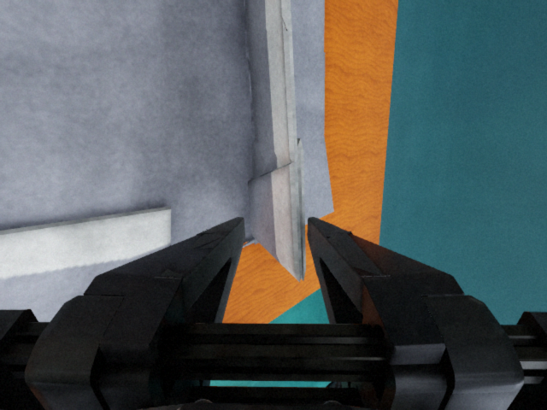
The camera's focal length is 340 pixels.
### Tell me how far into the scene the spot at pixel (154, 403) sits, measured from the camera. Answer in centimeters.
7.6 centimeters

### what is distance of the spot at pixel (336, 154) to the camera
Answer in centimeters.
32.9 centimeters

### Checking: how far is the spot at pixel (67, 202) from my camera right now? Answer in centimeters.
14.8 centimeters

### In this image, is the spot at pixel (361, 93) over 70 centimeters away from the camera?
No

